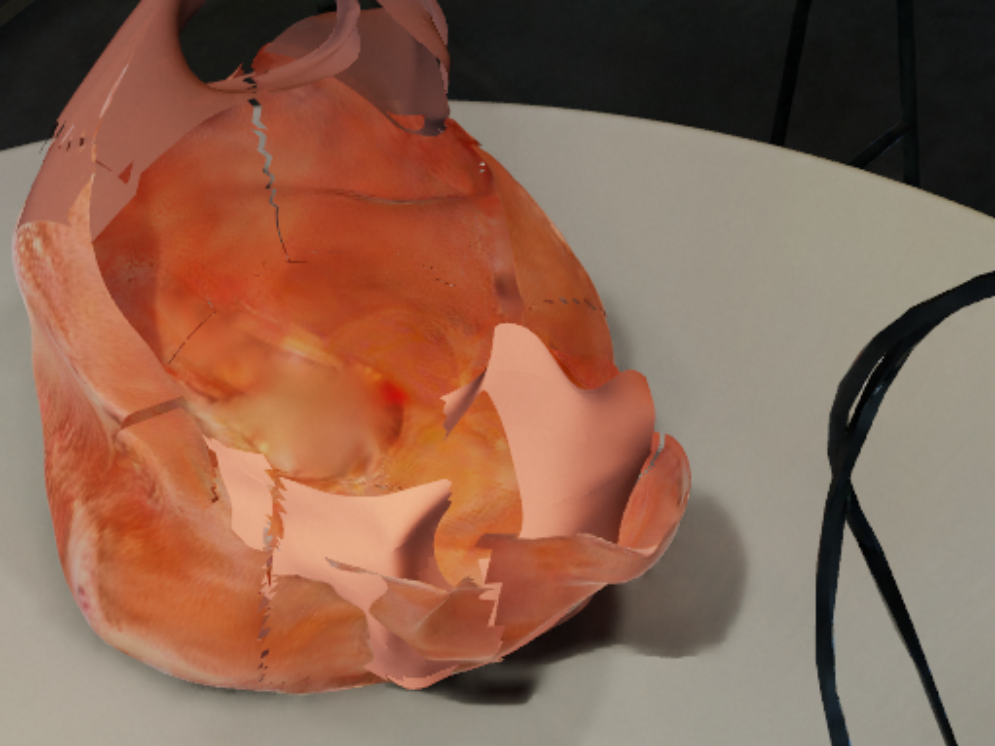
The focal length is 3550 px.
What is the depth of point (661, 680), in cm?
120.0
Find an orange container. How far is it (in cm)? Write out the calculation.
Pixel: (279, 452)
Edges: (111, 39), (462, 671)
Apparent span = √((462 - 111)² + (671 - 39)²) = 723 px
Actual span ≈ 24.9 cm
Depth = focal length × actual span / apparent span = 3550 × 24.9 / 723 = 122.3 cm
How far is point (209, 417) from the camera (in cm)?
128.3
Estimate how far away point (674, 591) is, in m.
1.22
